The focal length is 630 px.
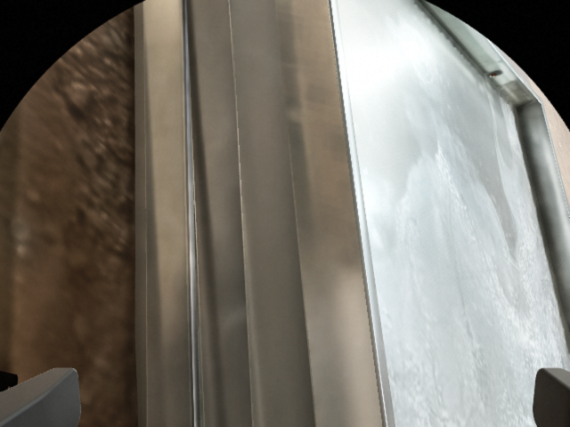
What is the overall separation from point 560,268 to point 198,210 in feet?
1.346

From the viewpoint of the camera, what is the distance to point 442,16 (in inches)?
19.13

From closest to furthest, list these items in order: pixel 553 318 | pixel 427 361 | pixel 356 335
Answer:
1. pixel 356 335
2. pixel 427 361
3. pixel 553 318

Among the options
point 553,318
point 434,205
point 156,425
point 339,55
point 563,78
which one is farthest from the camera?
point 553,318

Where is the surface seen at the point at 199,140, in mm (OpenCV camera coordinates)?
(-41, -35, 297)

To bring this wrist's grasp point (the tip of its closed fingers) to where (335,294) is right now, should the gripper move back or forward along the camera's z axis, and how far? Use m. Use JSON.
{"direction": "forward", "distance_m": 0.110}

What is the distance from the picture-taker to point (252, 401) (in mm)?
243

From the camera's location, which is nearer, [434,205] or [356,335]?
[356,335]

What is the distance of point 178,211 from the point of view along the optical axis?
0.313 m

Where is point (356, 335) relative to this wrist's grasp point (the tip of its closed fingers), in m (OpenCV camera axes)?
(0.021, 0.009, 0.102)

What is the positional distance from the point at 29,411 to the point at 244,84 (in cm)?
21.2

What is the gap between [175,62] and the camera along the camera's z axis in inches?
13.30

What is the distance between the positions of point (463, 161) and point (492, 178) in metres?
0.060

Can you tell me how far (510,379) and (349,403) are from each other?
0.223m

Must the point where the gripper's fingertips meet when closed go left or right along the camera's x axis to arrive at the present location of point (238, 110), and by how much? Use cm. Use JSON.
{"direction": "left", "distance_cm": 2.6}

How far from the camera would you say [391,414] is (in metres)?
0.213

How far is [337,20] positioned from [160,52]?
0.379 feet

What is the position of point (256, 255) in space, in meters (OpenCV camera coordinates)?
(-0.012, 0.018, 0.260)

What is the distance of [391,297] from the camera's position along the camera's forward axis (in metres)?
0.295

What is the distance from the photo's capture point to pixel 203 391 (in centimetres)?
26.0

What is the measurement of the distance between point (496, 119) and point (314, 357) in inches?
15.74

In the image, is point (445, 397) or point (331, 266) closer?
point (331, 266)

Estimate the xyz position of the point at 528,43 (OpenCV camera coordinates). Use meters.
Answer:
(0.006, -0.004, 0.017)

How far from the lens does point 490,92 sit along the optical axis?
0.569 metres

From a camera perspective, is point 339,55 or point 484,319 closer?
point 339,55

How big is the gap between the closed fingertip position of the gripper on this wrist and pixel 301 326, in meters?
0.123

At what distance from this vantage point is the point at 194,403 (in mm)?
285
